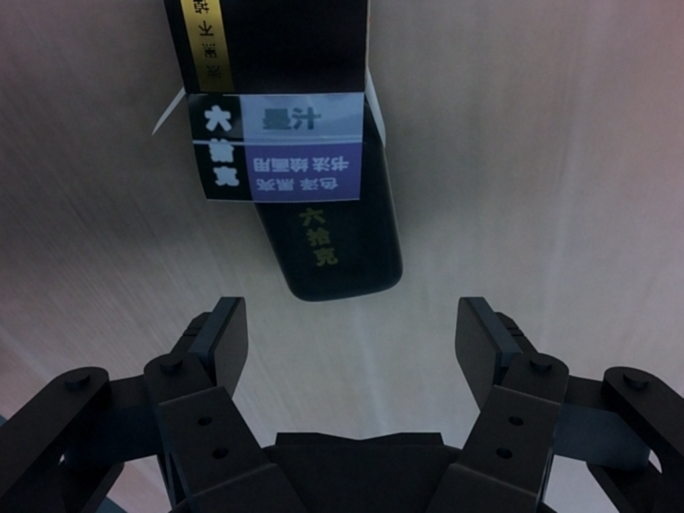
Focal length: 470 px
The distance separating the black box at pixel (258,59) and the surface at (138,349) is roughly 19.3 cm.
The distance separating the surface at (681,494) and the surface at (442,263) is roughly 14.1 cm.
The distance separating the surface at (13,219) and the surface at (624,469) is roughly 23.1 cm.
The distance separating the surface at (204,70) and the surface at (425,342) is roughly 18.2 cm.
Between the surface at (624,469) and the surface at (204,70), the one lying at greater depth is the surface at (204,70).
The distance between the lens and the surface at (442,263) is 21.7 cm.
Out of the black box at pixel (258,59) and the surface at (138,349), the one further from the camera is the surface at (138,349).
